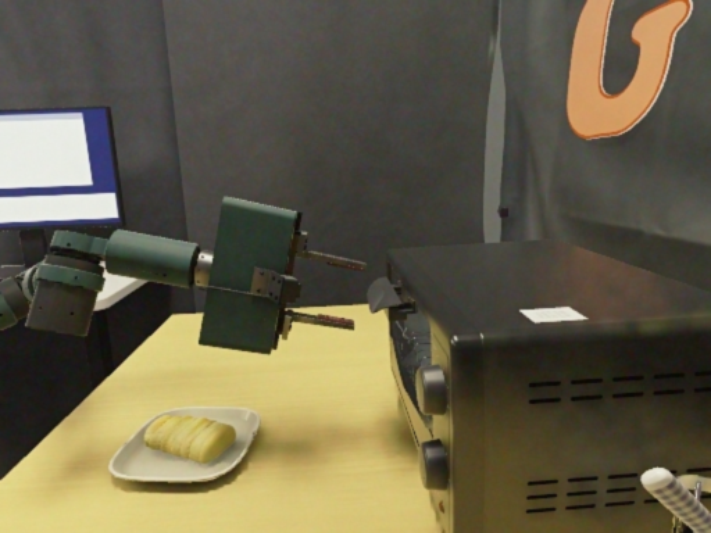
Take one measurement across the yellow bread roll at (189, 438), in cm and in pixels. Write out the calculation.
Real span ≈ 4.4 cm
Edge pixels: (184, 457), (195, 418)
Apparent span = √((195 - 184)² + (457 - 418)²) = 41 px
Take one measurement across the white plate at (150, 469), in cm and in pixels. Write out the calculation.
Real span ≈ 14.4 cm
Edge pixels: (123, 444), (249, 444)
Apparent span = 249 - 123 = 126 px
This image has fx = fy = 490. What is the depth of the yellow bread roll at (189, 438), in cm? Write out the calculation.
Depth = focal length × real span / apparent span = 490 × 4.4 / 41 = 52.6 cm
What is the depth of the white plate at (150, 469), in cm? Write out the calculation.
Depth = focal length × real span / apparent span = 490 × 14.4 / 126 = 56.0 cm
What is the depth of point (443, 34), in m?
1.243
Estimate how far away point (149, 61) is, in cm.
143.9
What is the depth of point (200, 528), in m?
0.443
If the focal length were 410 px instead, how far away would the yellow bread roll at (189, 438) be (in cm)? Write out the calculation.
Depth = focal length × real span / apparent span = 410 × 4.4 / 41 = 44.0 cm
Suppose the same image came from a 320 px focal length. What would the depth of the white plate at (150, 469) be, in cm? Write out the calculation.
Depth = focal length × real span / apparent span = 320 × 14.4 / 126 = 36.6 cm
